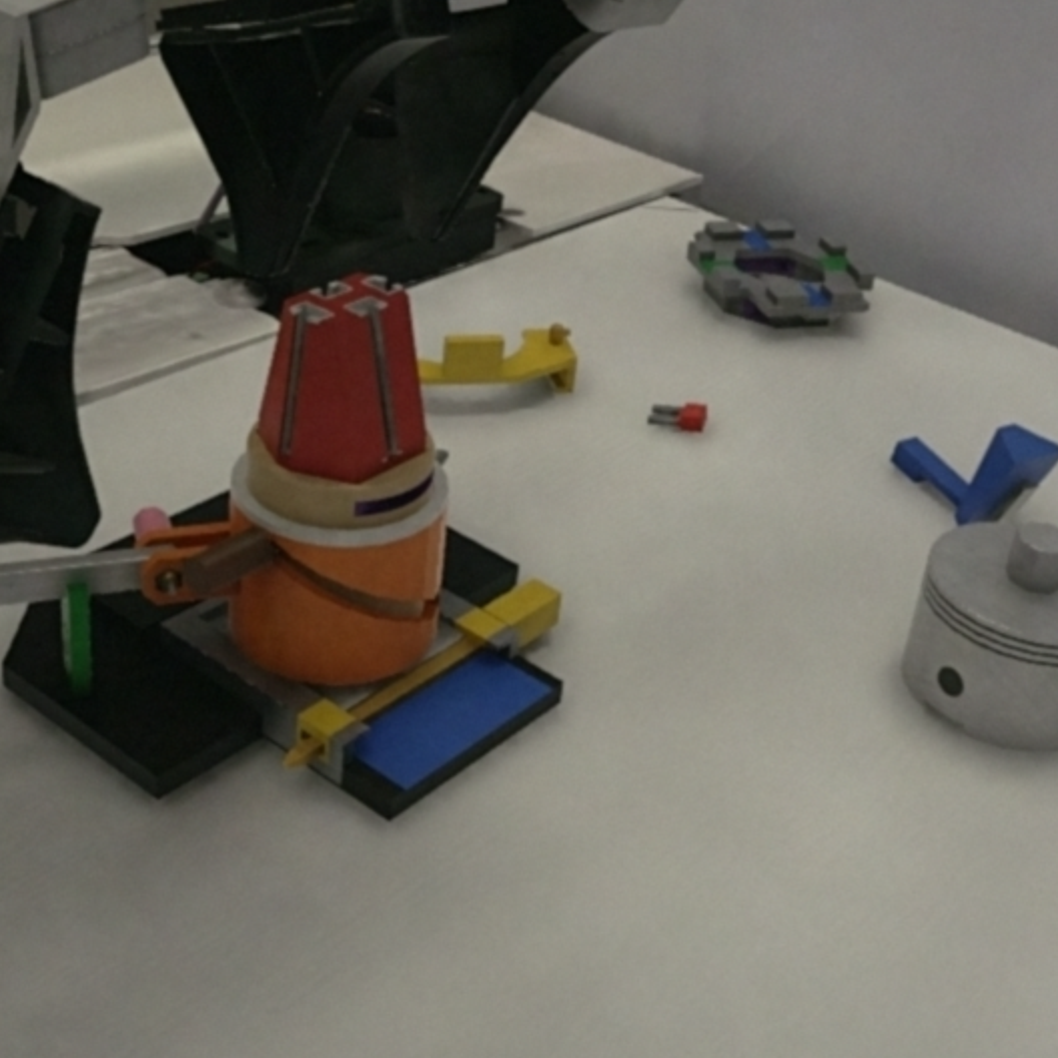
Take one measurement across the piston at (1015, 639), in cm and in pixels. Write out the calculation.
Actual size ~ 9.2 cm
Endpoints: (981, 742), (1054, 525)
Size in the image = sqrt((1054 - 981)**2 + (742 - 525)**2) = 229 px
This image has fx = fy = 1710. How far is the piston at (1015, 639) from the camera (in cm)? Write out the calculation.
Distance from the camera = focal length * actual size / size in the image = 1710 * 9.2 / 229 = 68.7 cm
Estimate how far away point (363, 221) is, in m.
1.00
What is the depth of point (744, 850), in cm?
61.9
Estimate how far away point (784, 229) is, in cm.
107.4
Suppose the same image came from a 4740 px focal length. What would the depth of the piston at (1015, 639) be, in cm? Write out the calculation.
Distance from the camera = focal length * actual size / size in the image = 4740 * 9.2 / 229 = 190.4 cm
